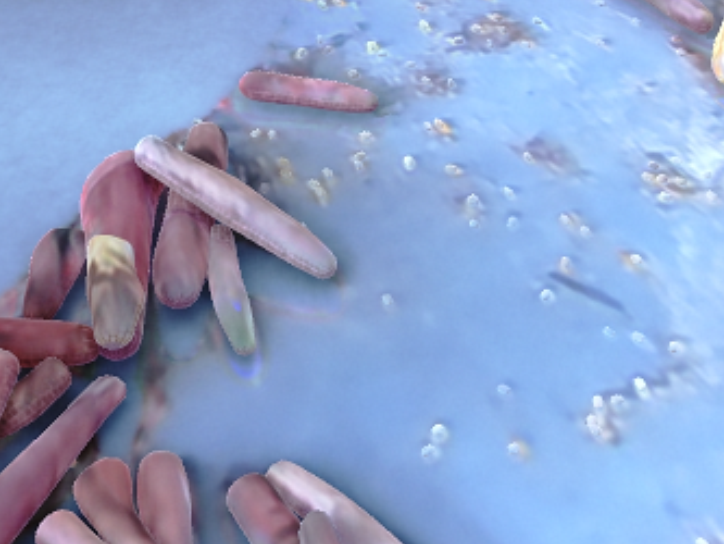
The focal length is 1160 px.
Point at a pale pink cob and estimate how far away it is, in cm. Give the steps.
Position in the image: (188, 181)
Endpoints: (137, 145), (336, 265)
Apparent size = √((336 - 137)² + (265 - 145)²) = 232 px
Actual size ≈ 16.9 cm
Distance from the camera = focal length × actual size / apparent size = 1160 × 16.9 / 232 = 84.5 cm
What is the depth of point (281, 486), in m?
0.737
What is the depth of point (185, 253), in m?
0.823
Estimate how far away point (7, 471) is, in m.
0.725
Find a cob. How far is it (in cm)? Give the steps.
Position in the image: (9, 488)
Endpoints: (15, 459), (51, 490)
Apparent size = √((51 - 15)² + (490 - 459)²) = 48 px
Actual size ≈ 3.0 cm
Distance from the camera = focal length × actual size / apparent size = 1160 × 3.0 / 48 = 72.5 cm
